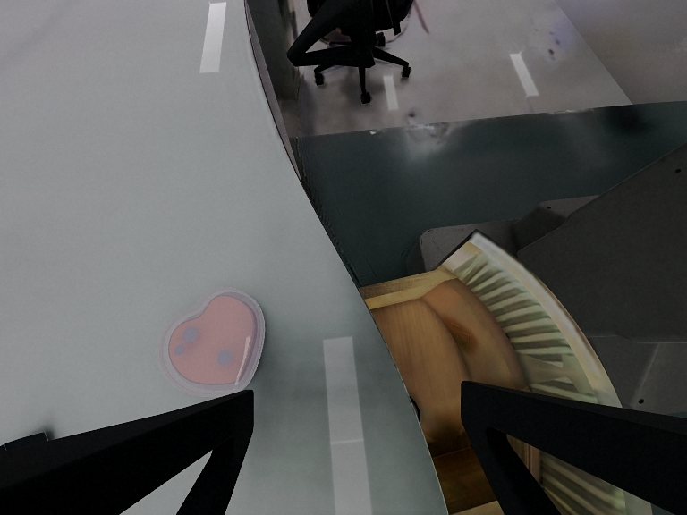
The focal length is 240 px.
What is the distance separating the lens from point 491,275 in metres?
0.24

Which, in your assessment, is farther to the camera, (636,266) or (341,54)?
(636,266)

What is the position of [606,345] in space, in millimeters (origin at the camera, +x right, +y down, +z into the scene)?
(533, 179, 490)

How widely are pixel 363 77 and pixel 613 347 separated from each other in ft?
5.98

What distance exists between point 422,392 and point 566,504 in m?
0.16

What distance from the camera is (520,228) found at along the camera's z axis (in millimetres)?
677

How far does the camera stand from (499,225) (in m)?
0.72

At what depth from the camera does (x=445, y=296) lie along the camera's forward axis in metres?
0.31

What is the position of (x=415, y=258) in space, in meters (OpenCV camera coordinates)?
(0.228, 0.004, 0.763)

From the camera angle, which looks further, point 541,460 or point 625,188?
point 625,188

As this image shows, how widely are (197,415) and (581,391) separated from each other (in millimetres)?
270

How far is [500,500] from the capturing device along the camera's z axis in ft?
0.20

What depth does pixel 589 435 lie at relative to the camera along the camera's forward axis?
0.134 feet

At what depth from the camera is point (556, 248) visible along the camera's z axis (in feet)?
1.25

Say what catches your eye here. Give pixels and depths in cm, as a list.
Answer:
- pink heart-shaped container (211, 336): 12.3 cm

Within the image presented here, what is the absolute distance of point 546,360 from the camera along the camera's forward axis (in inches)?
8.69

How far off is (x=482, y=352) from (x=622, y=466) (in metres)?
0.30

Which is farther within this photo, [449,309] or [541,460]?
[449,309]
